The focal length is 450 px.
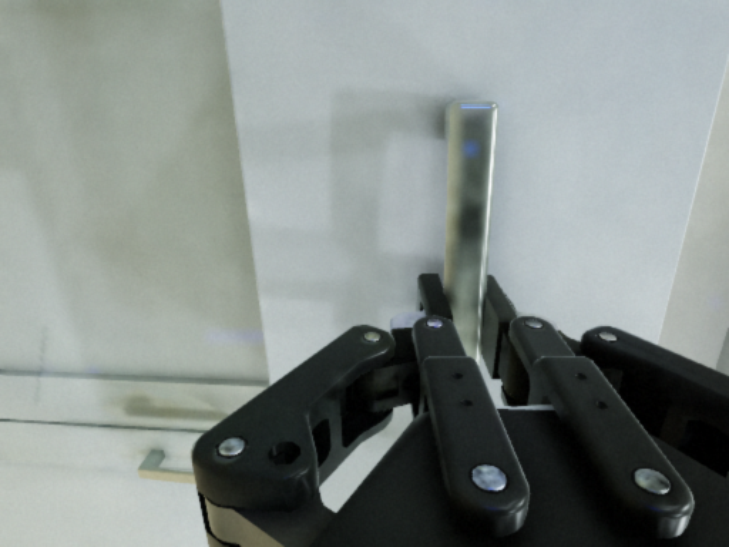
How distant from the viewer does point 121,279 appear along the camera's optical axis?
421 mm

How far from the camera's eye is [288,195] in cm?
17.3

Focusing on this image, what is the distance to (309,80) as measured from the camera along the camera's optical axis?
157 mm

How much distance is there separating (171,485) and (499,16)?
22.21 inches

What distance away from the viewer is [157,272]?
41.4 centimetres

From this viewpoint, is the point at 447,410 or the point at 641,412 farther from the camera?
the point at 641,412

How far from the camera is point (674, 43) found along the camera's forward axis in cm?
14.1

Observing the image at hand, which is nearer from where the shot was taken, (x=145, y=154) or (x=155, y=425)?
(x=145, y=154)

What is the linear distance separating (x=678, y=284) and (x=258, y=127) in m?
1.11

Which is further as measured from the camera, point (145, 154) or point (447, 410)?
point (145, 154)

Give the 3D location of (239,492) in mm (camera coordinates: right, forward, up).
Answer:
(-22, 79, -38)

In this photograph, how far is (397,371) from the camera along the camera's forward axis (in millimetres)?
120

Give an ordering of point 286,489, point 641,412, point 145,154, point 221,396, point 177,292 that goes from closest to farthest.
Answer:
point 286,489 < point 641,412 < point 145,154 < point 177,292 < point 221,396

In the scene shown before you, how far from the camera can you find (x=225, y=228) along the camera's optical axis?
390mm

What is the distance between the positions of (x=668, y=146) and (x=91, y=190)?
0.42 m

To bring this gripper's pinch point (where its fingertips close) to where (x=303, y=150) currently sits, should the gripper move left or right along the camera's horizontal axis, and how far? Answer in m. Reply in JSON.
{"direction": "left", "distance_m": 0.056}

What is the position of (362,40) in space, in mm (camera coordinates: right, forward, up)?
(-1, 150, 78)

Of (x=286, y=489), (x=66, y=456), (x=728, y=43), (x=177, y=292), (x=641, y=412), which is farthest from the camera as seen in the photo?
(x=66, y=456)

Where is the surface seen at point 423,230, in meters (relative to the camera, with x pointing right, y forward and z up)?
(0.023, 0.172, 0.017)

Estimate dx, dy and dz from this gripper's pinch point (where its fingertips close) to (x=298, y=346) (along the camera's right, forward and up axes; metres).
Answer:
(-0.063, 0.028, -0.023)

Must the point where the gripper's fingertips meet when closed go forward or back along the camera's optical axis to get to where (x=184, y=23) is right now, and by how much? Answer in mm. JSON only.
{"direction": "forward", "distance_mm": 161}

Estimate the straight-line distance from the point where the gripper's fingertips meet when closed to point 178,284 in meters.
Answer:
0.32

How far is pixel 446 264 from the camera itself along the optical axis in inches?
5.66

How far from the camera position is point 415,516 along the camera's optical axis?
0.238ft

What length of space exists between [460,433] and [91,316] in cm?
46.0

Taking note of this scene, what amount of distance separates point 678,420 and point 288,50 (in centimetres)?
15.6

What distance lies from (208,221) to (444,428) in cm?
35.0
